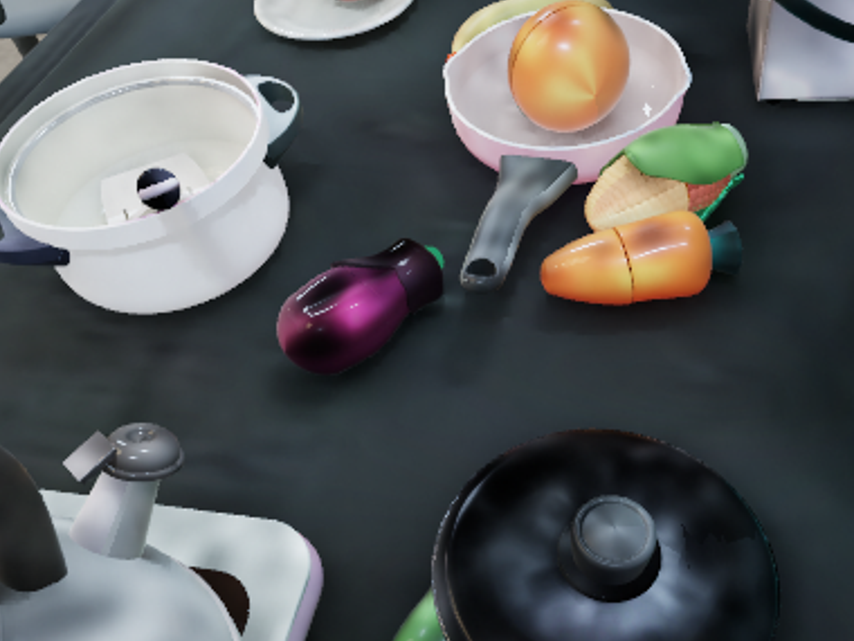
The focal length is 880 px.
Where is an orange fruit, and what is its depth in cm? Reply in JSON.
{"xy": [547, 55], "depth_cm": 39.0}
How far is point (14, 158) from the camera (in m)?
0.382
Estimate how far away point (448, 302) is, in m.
0.379
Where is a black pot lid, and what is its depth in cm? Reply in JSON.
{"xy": [632, 561], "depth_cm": 26.3}
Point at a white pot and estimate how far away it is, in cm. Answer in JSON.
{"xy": [52, 214], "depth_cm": 40.3}
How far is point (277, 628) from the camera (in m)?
0.260
